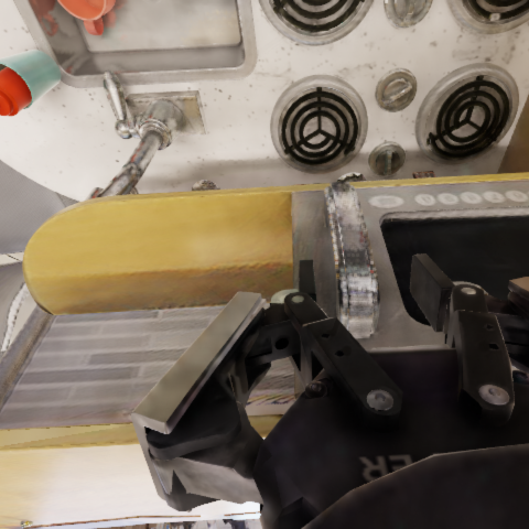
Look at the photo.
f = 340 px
**Where does the teal cup near (x=30, y=64) sit relative to the end effector, in its frame, along all three axes?**
left: 324 millimeters / up: 116 millimeters / forward: 276 millimeters

**Which of the two, the surface at (x=64, y=355) or the tap lever, is closer to the fingers of the gripper?**
the surface at (x=64, y=355)

**How far left/right must the TCP travel to sit in line with the faucet near (x=125, y=176)?**
left: 200 millimeters

